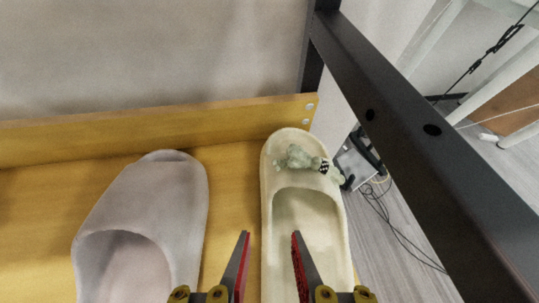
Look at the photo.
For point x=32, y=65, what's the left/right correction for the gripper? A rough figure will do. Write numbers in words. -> Twenty-eight centimetres to the left
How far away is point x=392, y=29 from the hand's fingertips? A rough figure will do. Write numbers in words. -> Thirty centimetres
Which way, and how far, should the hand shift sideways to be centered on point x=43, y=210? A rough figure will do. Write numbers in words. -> Thirty centimetres to the left
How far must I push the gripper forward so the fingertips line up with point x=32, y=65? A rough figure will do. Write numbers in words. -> Seven centimetres
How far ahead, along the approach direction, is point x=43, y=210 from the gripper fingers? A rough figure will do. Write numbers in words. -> Seven centimetres
